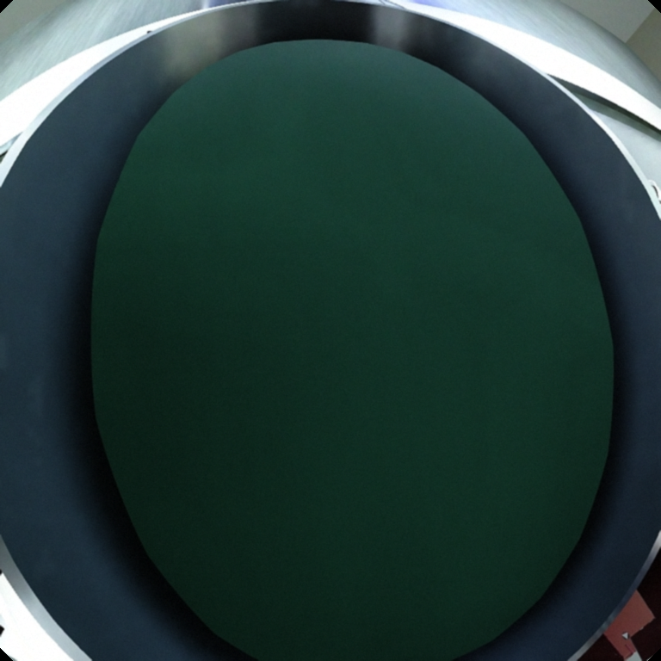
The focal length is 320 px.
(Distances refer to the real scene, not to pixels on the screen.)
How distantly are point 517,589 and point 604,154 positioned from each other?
0.154 feet

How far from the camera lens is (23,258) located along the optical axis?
0.054 ft

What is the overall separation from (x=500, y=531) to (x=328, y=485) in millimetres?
15

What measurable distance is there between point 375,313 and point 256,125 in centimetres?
2.2

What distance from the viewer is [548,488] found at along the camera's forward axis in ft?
0.065

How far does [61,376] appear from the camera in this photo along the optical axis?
0.020 metres

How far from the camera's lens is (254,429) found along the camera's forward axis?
19mm

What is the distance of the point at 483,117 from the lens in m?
0.028

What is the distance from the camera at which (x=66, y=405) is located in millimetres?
20

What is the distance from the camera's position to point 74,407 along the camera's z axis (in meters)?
0.021

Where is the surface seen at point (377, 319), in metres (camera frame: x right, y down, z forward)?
(0.003, -0.001, 0.022)

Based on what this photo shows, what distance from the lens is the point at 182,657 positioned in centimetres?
1.5

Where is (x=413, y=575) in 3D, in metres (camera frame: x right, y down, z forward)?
(0.006, 0.019, 0.019)

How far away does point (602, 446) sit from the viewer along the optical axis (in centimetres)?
2.0

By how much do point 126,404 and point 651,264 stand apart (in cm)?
4.8

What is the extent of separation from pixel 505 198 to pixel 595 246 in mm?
16

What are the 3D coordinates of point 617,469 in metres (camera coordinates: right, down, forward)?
(0.032, 0.016, 0.022)
